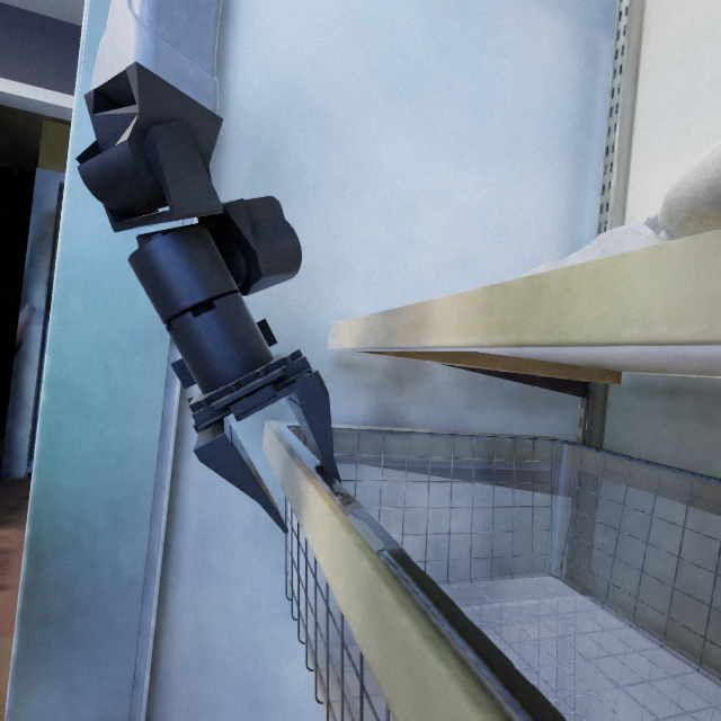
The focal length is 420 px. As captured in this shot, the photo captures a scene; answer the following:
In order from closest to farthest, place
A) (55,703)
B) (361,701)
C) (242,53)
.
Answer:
(361,701) → (55,703) → (242,53)

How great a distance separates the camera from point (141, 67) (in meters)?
0.23

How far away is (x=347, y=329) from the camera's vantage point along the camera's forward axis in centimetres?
45.8

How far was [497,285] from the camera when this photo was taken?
0.21m

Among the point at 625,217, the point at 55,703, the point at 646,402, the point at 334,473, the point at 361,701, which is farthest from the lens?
the point at 625,217

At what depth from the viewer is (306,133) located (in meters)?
0.57

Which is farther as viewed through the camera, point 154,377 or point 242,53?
point 242,53

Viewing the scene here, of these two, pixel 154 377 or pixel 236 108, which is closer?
pixel 154 377

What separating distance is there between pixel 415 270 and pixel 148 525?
1.553ft

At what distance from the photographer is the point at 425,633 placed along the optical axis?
0.414 ft

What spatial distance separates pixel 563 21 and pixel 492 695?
933mm

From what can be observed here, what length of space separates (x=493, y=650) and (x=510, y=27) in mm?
846

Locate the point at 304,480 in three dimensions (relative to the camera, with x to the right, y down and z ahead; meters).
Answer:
(-0.037, 0.080, 0.283)

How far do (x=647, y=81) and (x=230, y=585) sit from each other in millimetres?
969

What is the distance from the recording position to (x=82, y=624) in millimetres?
455

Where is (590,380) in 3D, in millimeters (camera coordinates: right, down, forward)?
(334, 29, 614)

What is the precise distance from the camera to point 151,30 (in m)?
0.24

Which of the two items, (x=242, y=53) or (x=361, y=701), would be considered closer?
(x=361, y=701)

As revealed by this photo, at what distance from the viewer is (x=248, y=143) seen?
1.785 ft

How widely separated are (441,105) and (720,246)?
621 millimetres

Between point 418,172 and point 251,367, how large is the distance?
0.47 metres

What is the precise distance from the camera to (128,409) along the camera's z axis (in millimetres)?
466

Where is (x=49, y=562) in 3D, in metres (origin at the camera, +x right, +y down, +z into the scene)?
(-0.328, 0.213, 0.446)
